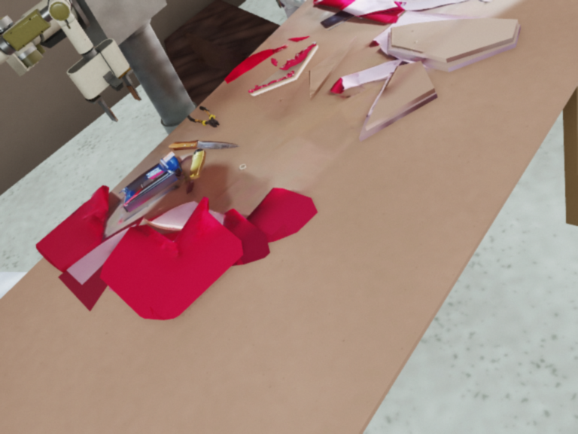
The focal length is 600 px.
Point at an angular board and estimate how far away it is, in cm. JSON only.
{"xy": [274, 80], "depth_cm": 211.7}
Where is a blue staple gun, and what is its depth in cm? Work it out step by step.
Pixel: (158, 181)
Edges: (125, 198), (180, 163)
Size in pixels = sqrt((180 - 125)^2 + (198 - 163)^2) = 65 px
True size ≈ 21.0 cm
Distance from the camera = focal length * true size / size in pixels = 600 * 21.0 / 65 = 193.8 cm
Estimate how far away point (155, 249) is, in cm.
164.4
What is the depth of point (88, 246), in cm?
184.0
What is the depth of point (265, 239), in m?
1.589
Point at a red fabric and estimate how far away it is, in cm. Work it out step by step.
Pixel: (79, 226)
Edges: (48, 261), (108, 207)
Size in pixels = sqrt((108 - 48)^2 + (261 - 207)^2) = 81 px
True size ≈ 24.7 cm
Distance from the camera = focal length * true size / size in pixels = 600 * 24.7 / 81 = 183.0 cm
